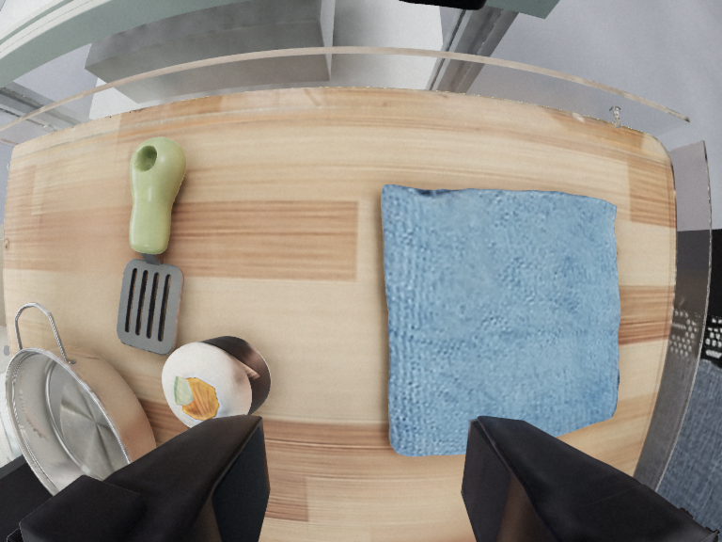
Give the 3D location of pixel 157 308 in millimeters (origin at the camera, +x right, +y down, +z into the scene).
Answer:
(-83, 15, 123)

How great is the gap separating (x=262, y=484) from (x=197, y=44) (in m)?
0.452

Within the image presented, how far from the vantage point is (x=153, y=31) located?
302mm

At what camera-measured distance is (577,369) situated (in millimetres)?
124

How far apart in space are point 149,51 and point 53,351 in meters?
0.395

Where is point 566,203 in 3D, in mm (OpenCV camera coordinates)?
(84, -28, 122)

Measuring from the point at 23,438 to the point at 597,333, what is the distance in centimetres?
29.5

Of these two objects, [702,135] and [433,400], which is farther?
[702,135]

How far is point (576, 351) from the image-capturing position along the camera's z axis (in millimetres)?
125

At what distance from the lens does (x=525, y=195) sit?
4.81 inches

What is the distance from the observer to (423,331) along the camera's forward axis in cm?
12.3

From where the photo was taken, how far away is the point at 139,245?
11.3 centimetres

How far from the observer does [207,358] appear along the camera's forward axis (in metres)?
0.094

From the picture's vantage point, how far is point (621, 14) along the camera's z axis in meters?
0.608

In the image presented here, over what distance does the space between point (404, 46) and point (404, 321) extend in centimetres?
49.7

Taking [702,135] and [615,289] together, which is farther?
[702,135]

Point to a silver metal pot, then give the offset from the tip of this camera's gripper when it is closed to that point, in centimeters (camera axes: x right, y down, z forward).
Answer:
(59,438), offset (-17.7, 5.8, 6.3)

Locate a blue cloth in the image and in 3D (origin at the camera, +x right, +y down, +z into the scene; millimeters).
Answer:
[476, 331], at (44, 23, 124)
